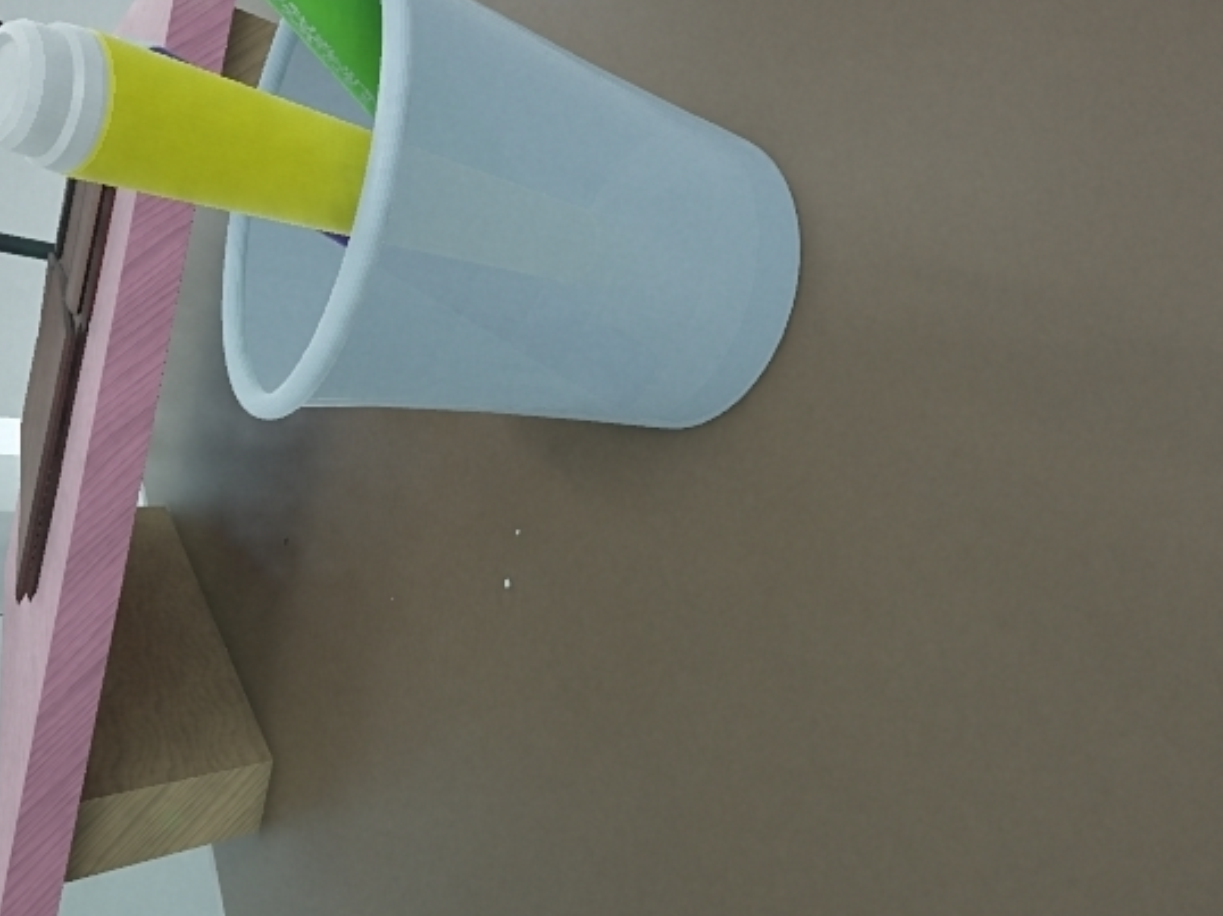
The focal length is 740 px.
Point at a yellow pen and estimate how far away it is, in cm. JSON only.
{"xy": [69, 94], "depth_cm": 7.8}
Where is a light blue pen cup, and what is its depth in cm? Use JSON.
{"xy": [624, 294], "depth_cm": 14.4}
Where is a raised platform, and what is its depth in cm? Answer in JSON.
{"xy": [162, 687], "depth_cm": 43.2}
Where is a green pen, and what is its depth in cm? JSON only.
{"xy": [342, 17], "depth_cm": 12.0}
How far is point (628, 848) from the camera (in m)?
0.194
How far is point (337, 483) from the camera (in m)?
0.381
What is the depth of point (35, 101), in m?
0.076
